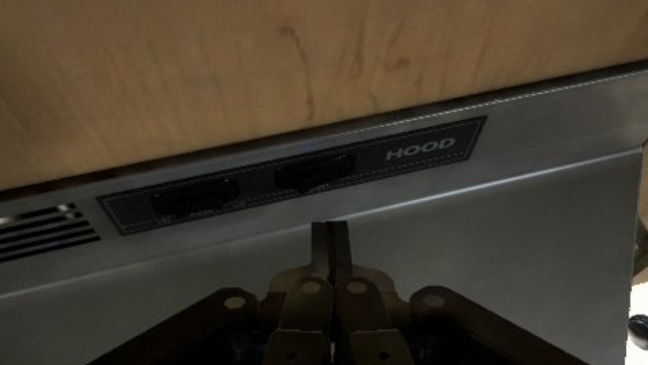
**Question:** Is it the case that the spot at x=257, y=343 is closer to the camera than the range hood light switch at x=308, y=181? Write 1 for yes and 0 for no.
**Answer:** 1

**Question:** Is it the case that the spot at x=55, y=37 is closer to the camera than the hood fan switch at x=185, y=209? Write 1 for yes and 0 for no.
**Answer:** 1

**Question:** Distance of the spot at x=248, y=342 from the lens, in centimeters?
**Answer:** Looks like 13.3 centimeters.

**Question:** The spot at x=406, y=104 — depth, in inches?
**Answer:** The depth is 7.6 inches.

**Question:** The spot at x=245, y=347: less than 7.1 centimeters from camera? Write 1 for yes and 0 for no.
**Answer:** 0

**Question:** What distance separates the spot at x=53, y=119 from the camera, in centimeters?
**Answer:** Looks like 15.6 centimeters.

